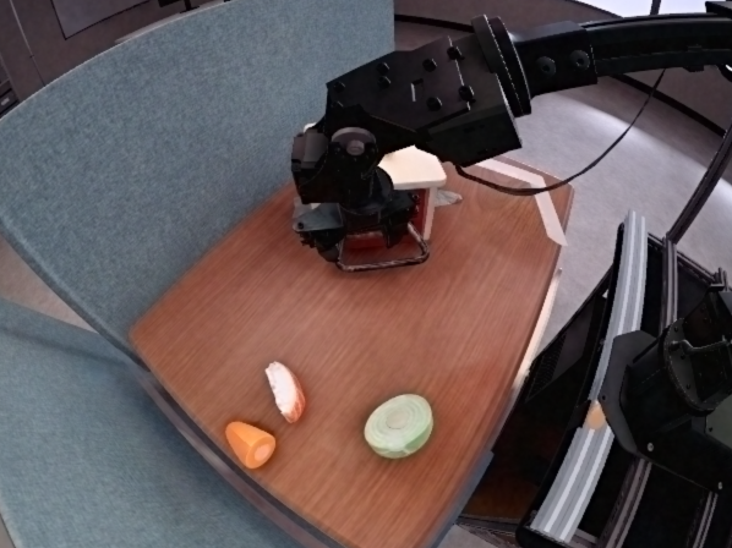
(1) Verify: the point at <506, 268> has smaller depth from the camera than the halved green vegetable seen at <393, 425>.
A: No
B: Yes
Solution: A
(2) farther from camera: the point at <60, 289> than the point at <48, 329>?
A: No
B: Yes
Solution: A
(3) What is the Euclidean distance between the halved green vegetable seen at <393, 425> and the point at <506, 268>?
A: 23.5 centimeters
B: 11.4 centimeters
C: 5.5 centimeters
Solution: A
(4) Compare the depth of the point at <83, 447> and the point at <446, 129>. Which is farther?
A: the point at <83, 447>
B: the point at <446, 129>
Solution: A
